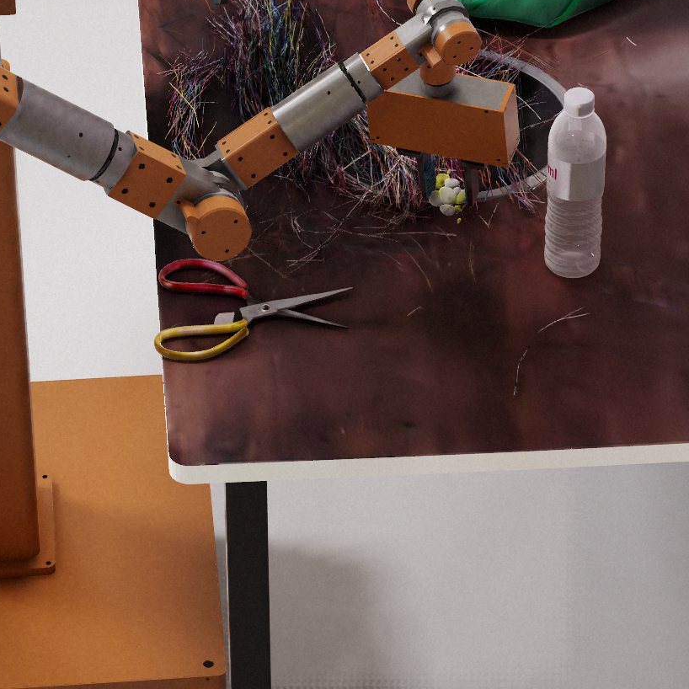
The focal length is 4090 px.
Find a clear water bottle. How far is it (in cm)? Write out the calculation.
Location: (582, 237)
Edges: (546, 191), (603, 193)
Apparent size = √((603 − 546)² + (193 − 191)²) = 57 px
Physical size ≈ 6.2 cm
Distance = focal length × physical size / apparent size = 4090 × 6.2 / 57 = 444.9 cm
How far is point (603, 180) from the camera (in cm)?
448.8
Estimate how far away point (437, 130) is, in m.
4.39
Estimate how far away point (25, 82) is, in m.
4.11
